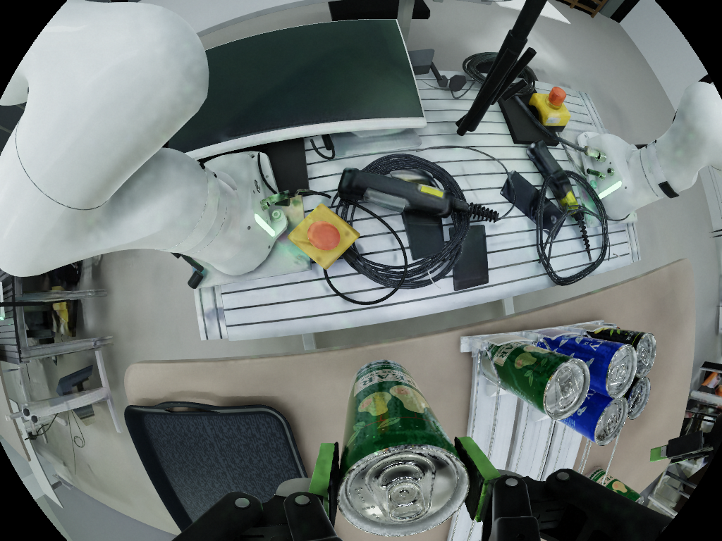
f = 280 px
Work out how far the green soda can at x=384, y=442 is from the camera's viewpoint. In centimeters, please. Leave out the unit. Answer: 9
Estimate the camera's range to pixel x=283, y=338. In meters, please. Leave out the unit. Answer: 1.20
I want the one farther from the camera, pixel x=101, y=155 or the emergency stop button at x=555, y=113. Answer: emergency stop button at x=555, y=113
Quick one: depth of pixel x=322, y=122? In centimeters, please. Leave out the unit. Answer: 42
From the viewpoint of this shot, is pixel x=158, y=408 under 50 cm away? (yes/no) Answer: yes
